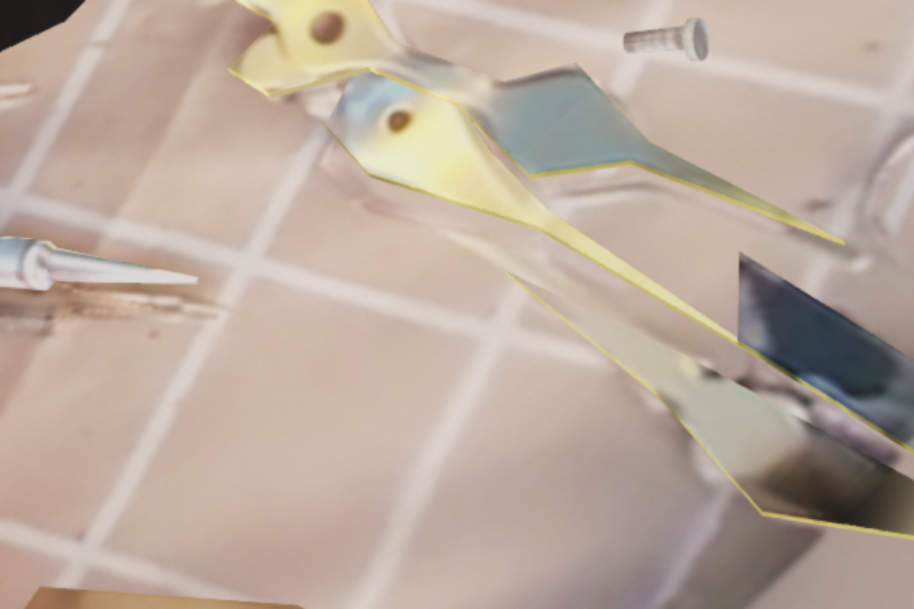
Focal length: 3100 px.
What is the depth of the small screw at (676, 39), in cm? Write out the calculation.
Real span ≈ 1.2 cm
Edges: (624, 39), (708, 39)
Span in pixels = 708 - 624 = 84 px
Distance = focal length · real span / span in pixels = 3100 · 1.2 / 84 = 44.3 cm
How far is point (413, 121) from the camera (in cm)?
44.3
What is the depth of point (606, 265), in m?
0.425
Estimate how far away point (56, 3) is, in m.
0.337
